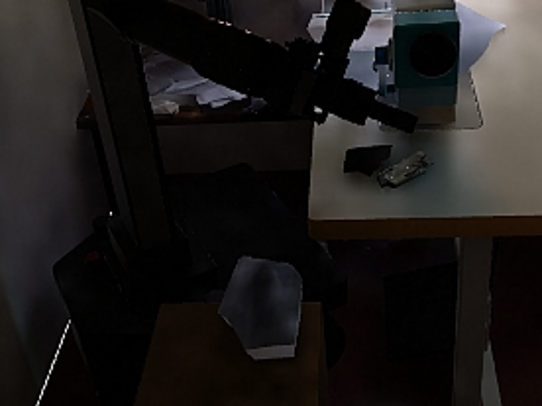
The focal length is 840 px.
The real-world distance between the grey cloth at (270, 293) and pixel (195, 226) is approximately 55cm.
The camera depth at the grey cloth at (270, 293) is 161cm.
Relative to the camera, pixel (195, 226) sits at a depth of 212cm.
The camera's distance to pixel (220, 106) comes out to 227cm.
Checking pixel (370, 197) against pixel (199, 330), the one with less depth is pixel (370, 197).
The camera's distance to pixel (248, 281) comes out to 165cm.
Relative to the camera, pixel (87, 169) sits at a depth of 247cm.
